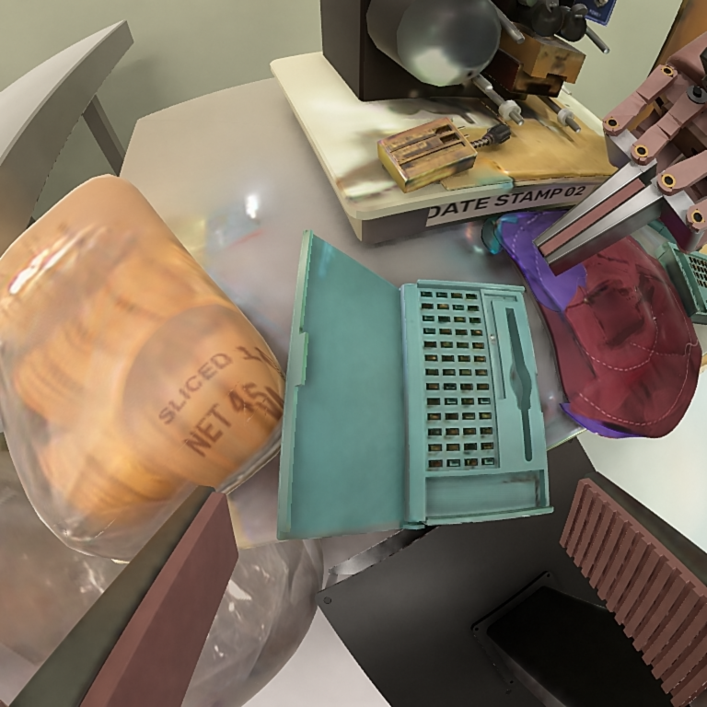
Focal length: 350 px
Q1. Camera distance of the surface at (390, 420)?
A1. It's roughly 15 centimeters from the lens.

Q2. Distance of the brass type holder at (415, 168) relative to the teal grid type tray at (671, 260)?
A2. Just about 24 centimeters.

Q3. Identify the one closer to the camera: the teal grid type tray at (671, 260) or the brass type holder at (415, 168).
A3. The brass type holder.

